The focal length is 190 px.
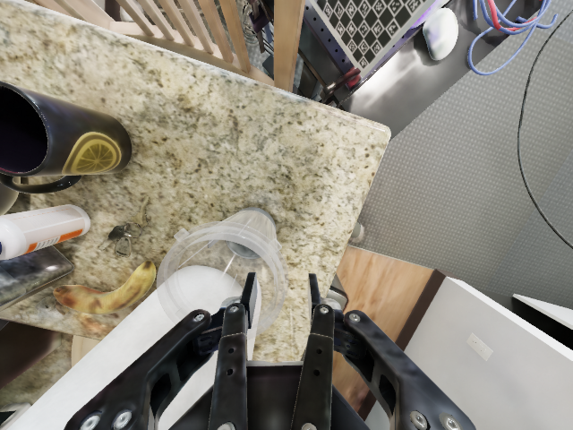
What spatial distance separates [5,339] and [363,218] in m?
1.461

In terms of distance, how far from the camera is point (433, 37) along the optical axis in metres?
0.404

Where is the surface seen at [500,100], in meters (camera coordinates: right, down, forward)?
(1.299, -0.695, 1.144)

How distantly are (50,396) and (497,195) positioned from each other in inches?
78.67

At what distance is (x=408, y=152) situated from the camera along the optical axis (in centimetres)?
121.2

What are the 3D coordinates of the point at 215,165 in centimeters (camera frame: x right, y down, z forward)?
(-10.4, -7.3, 27.6)

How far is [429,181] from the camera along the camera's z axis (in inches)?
49.50

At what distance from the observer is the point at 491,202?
1298 millimetres

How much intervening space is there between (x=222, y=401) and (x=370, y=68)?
1.768 ft

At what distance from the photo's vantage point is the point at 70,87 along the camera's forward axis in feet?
0.819

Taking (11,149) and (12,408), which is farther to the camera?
(12,408)

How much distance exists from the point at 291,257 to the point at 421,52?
0.554 metres

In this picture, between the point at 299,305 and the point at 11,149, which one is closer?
the point at 11,149

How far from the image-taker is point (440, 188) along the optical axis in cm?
127.0

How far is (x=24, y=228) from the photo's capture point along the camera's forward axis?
0.220m

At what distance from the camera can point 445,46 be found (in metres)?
0.412

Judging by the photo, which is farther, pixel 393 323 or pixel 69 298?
pixel 393 323

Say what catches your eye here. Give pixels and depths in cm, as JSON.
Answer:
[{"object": "banana", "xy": [88, 297], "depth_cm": 29.8}, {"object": "keys", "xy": [124, 247], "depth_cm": 30.2}, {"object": "white rounded block", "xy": [438, 29], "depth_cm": 39.9}]
